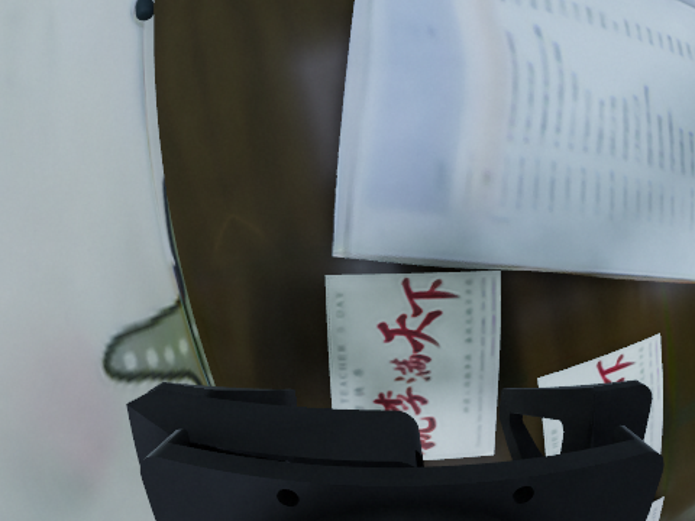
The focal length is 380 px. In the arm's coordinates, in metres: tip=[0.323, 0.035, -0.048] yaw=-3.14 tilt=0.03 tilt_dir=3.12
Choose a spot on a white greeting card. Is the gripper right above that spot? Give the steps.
White greeting card: at (448, 319)
Going straight down, the gripper lands at: (395, 376)
Gap right in the image ≈ 0.027 m
Gap up in the image ≈ 0.031 m
Image right, in the arm's axes = (cos(yaw), sin(yaw)) = (cos(-3.14), sin(-3.14)) = (-1.000, -0.002)
Image up, in the arm's axes = (-sin(yaw), cos(yaw)) = (0.002, -1.000)
Move = gap right * image right + gap up * image up = 0.027 * (-1.000, -0.002) + 0.031 * (0.002, -1.000) = (-0.027, -0.031) m
New position = tip + move = (0.323, 0.035) + (-0.027, -0.031) = (0.296, 0.004) m
Distance to move = sqrt((-0.027)^2 + (-0.031)^2) = 0.041 m
Lined up (within 0.02 m)? 0.041 >= 0.02, so no
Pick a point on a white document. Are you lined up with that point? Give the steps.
White document: at (533, 165)
Going straight down, the gripper lands at: (395, 376)
Gap right in the image ≈ 0.072 m
Gap up in the image ≈ 0.111 m
Image right, in the arm's axes = (cos(yaw), sin(yaw)) = (cos(-3.14), sin(-3.14)) = (-1.000, -0.002)
Image up, in the arm's axes = (-sin(yaw), cos(yaw)) = (0.002, -1.000)
Move = gap right * image right + gap up * image up = 0.072 * (-1.000, -0.002) + 0.111 * (0.002, -1.000) = (-0.072, -0.111) m
New position = tip + move = (0.323, 0.035) + (-0.072, -0.111) = (0.251, -0.076) m
Distance to move = sqrt((-0.072)^2 + (-0.111)^2) = 0.132 m
Lined up (within 0.02 m)? 0.132 >= 0.02, so no
